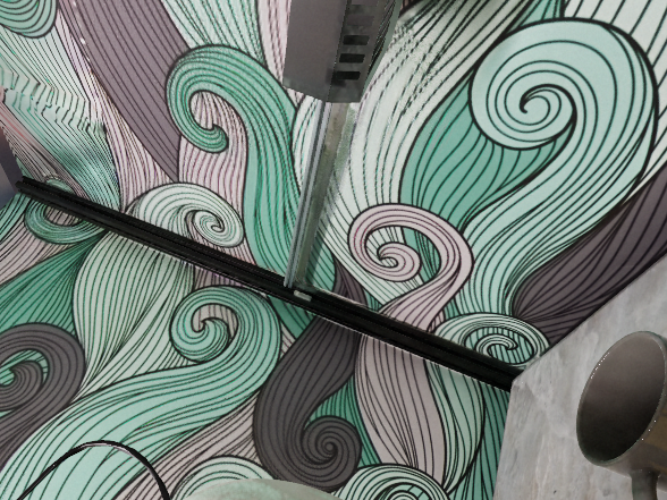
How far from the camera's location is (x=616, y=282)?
0.656 m

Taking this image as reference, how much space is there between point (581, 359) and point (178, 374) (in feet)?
1.807

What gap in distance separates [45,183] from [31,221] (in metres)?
0.079

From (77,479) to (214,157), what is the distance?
487 mm

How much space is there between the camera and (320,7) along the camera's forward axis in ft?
1.177

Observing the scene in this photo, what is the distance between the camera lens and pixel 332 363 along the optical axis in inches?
32.47

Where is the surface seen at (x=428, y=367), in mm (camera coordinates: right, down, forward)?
(151, 198, 852)

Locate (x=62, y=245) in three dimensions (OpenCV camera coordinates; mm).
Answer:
(-483, -7, 869)

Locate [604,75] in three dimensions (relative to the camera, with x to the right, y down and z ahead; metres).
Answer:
(0.235, -0.152, 0.499)

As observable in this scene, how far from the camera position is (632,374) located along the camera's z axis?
0.335 metres

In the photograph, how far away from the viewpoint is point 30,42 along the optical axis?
674 mm

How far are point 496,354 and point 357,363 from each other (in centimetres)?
22.0

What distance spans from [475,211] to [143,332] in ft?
1.744

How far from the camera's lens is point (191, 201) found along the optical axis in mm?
813

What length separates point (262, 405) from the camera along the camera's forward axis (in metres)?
0.761

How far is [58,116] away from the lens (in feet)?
2.509

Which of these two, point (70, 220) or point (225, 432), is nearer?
point (225, 432)

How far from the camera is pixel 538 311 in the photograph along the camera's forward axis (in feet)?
2.420

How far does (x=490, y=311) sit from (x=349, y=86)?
476mm
